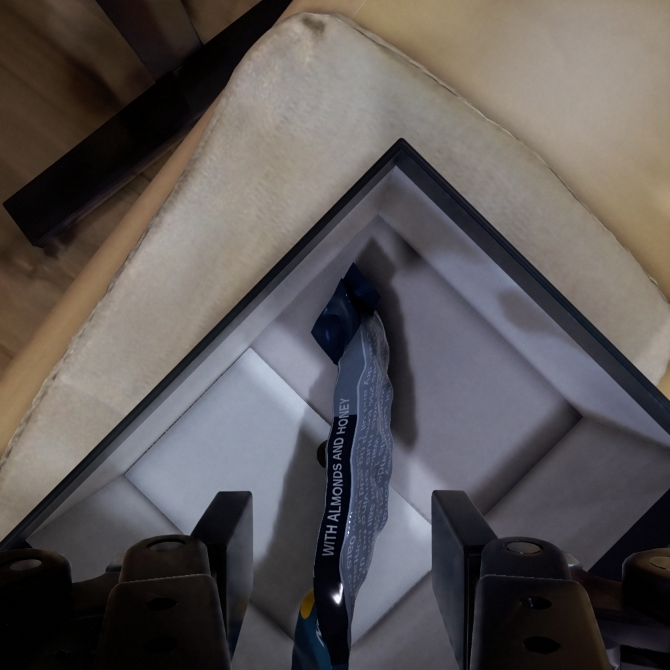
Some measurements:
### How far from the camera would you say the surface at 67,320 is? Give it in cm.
28.3

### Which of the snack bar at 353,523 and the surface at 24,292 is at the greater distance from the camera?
surface at 24,292

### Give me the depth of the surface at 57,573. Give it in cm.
9.0

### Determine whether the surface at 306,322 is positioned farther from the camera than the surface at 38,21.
no

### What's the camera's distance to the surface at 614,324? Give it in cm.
26.6

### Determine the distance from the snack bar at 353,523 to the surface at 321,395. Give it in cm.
7.1

